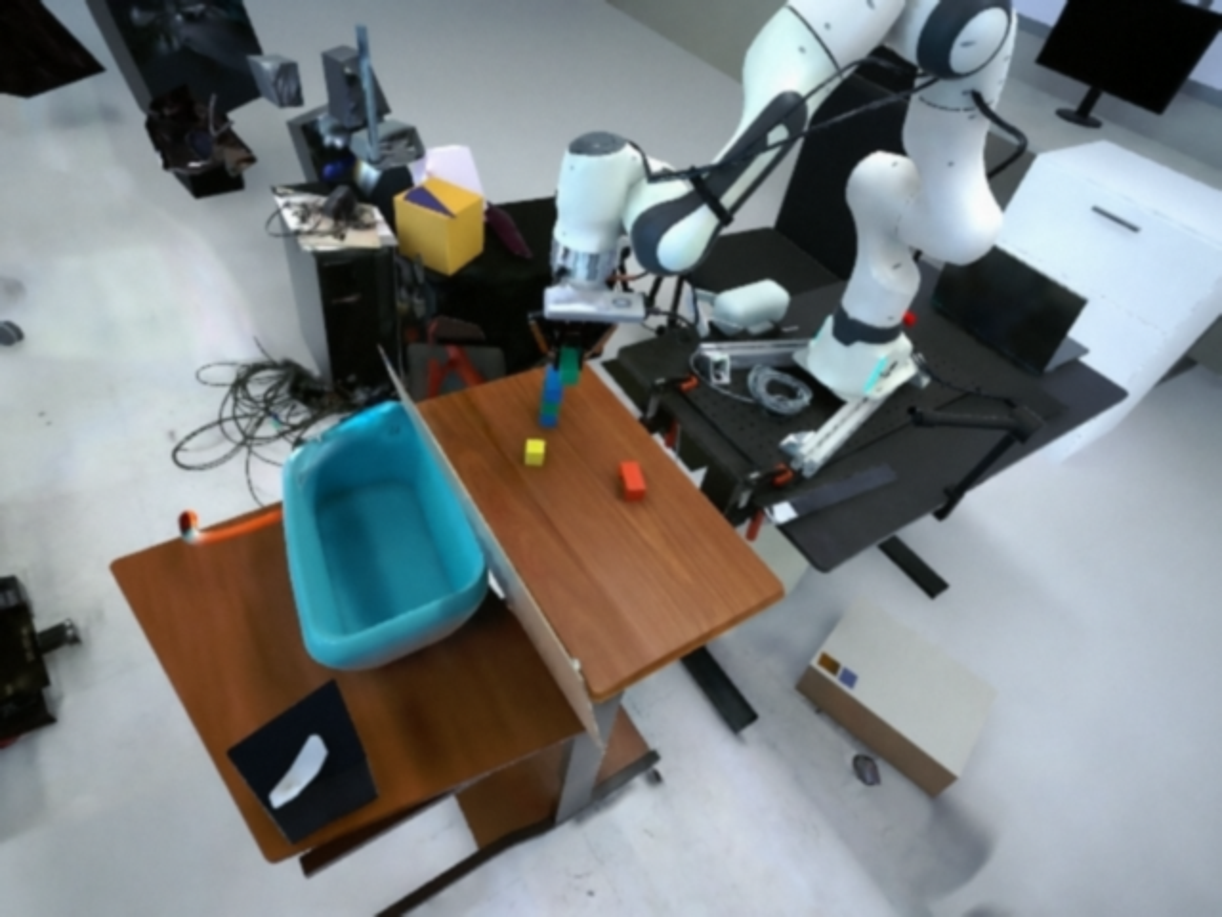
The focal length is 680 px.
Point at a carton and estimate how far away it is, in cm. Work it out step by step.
Position in the image: (913, 681)
Edges: (866, 744), (936, 647)
Apparent size = √((936 - 866)² + (744 - 647)²) = 120 px
Physical size ≈ 30.3 cm
Distance = focal length × physical size / apparent size = 680 × 30.3 / 120 = 171.7 cm
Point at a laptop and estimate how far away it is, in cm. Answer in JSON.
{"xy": [1012, 289], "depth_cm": 145.3}
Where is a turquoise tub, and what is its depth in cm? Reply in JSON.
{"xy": [405, 554], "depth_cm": 110.9}
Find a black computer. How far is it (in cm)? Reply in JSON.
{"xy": [344, 331], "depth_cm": 198.5}
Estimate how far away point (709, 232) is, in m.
0.830
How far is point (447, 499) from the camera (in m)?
1.027
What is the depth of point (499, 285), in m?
2.051
